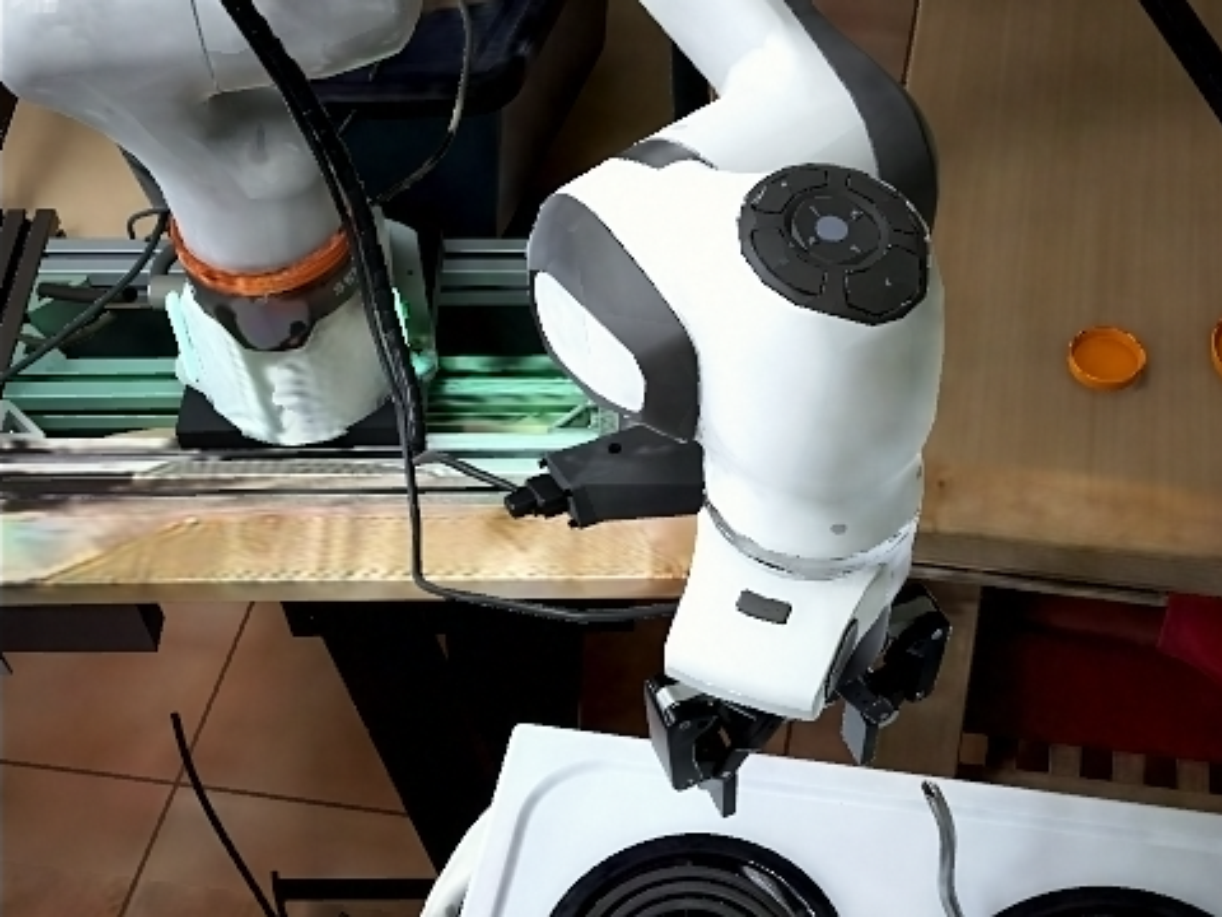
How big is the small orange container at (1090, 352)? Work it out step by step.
Actual size ≈ 6.0 cm
Edges: (1069, 359), (1144, 359)
Size in pixels = 1144 − 1069 = 75 px
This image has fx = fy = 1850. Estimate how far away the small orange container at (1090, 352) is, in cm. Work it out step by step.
Distance from the camera = focal length × actual size / size in pixels = 1850 × 6.0 / 75 = 148.0 cm
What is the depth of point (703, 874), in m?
1.12
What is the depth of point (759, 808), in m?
1.16
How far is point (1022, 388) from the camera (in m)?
1.45
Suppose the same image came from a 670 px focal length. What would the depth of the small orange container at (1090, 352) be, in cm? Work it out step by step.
Distance from the camera = focal length × actual size / size in pixels = 670 × 6.0 / 75 = 53.6 cm
